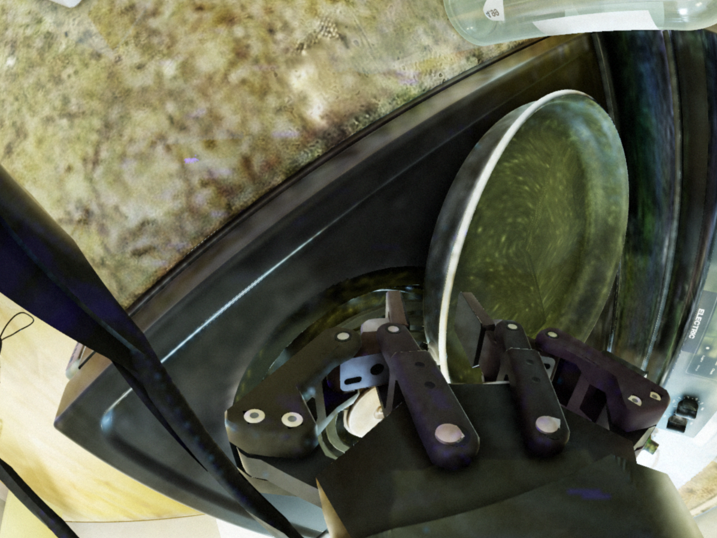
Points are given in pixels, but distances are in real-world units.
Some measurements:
As the crow flies, point (72, 72) to point (299, 429) is 8.9 inches.
Along the camera's viewing axis, point (72, 72) is 5.0 inches out.
Measured in 3D, the distance from point (172, 286) to point (182, 174) is 2.7 inches.
The distance from point (169, 120) to point (280, 124) is 2.8 inches.
Relative to the camera, point (299, 429) sits at a depth of 2.9 inches.
Of point (280, 124) and point (417, 483), the shallower in depth is point (417, 483).
